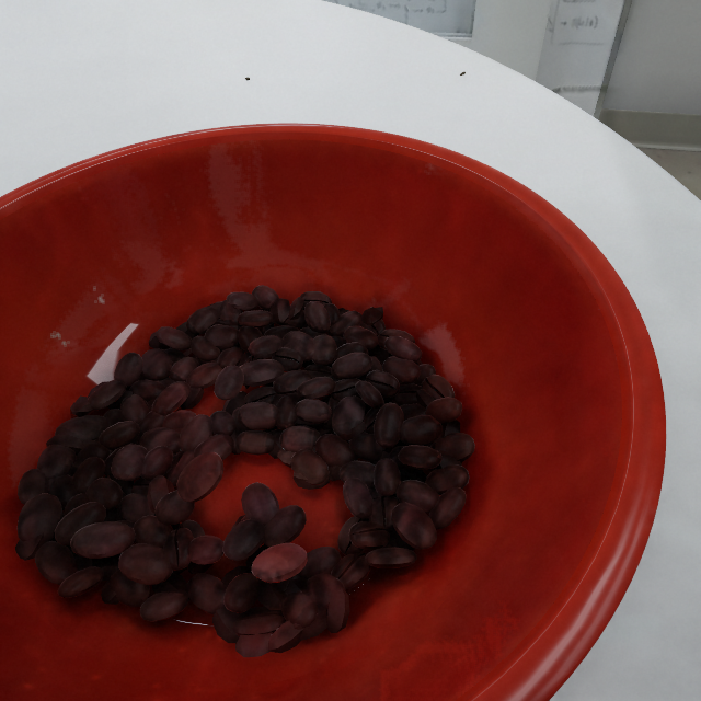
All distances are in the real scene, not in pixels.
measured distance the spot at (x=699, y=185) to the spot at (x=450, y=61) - 147 centimeters
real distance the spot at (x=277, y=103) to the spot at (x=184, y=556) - 25 centimeters
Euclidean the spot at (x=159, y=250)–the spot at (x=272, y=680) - 12 centimeters
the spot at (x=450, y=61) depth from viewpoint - 32 centimeters
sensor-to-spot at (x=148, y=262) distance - 17 centimeters
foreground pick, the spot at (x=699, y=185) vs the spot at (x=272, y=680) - the spot at (x=272, y=680)
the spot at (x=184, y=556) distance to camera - 12 centimeters
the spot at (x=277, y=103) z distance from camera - 29 centimeters
